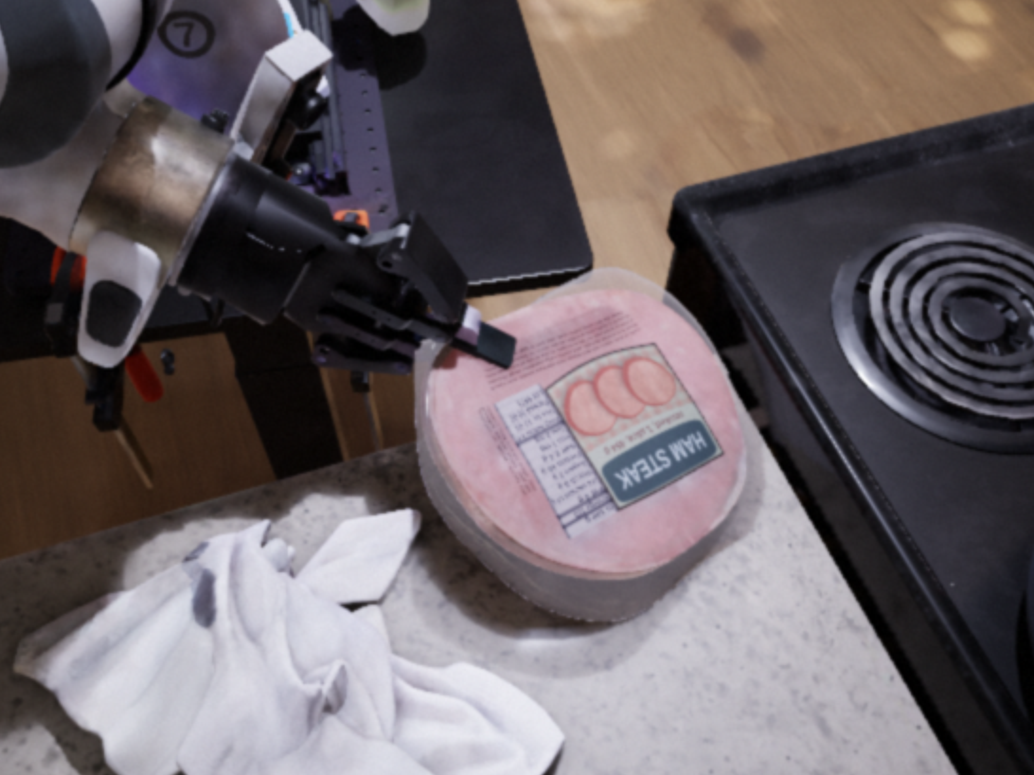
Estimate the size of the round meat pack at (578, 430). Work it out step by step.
Real span ~ 18.4 cm
Endpoints: (528, 307), (650, 606)
Span in the image = sqrt((650 - 528)**2 + (606 - 307)**2) = 323 px
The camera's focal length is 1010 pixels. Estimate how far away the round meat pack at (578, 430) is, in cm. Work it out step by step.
Distance = focal length * real span / span in the image = 1010 * 18.4 / 323 = 57.5 cm
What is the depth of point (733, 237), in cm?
68.9
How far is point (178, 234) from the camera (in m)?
0.483
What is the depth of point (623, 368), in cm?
61.0
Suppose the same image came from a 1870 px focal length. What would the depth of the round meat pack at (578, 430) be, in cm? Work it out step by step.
Distance = focal length * real span / span in the image = 1870 * 18.4 / 323 = 106.5 cm
